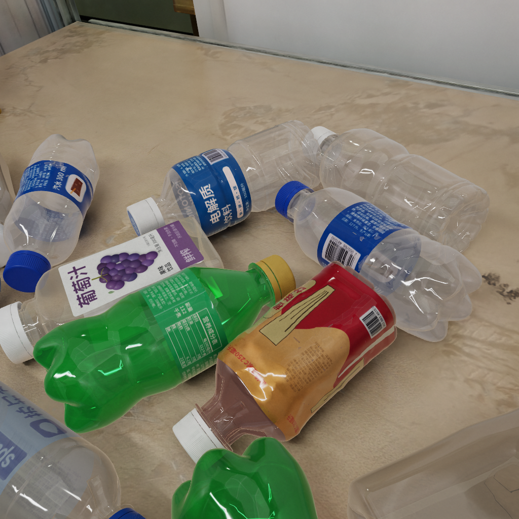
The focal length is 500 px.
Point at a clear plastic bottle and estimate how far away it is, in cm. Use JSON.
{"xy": [425, 310], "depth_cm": 29.0}
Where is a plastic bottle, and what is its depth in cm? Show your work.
Pixel: (281, 358)
Endpoints: (210, 439), (372, 283)
Size in the image = √((372 − 210)² + (439 − 283)²) = 225 px
Real size ≈ 11.8 cm
Depth = focal length × real size / size in the image = 500 × 11.8 / 225 = 26.2 cm
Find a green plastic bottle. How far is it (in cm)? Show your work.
Pixel: (198, 326)
Endpoints: (48, 395), (270, 269)
Size in the image = √((270 − 48)² + (395 − 269)²) = 255 px
Real size ≈ 14.6 cm
Depth = focal length × real size / size in the image = 500 × 14.6 / 255 = 28.6 cm
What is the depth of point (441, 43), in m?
0.626
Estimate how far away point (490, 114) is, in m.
0.513
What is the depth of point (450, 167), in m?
0.456
